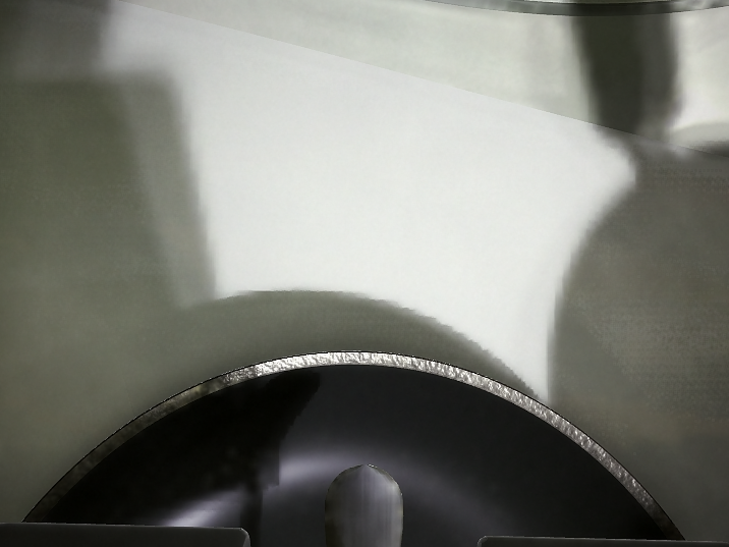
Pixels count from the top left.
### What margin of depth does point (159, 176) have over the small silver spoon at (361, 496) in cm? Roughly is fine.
10 cm

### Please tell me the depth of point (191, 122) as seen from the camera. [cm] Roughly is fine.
26 cm

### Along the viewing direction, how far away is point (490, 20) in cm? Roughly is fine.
25 cm

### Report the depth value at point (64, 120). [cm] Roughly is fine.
26 cm

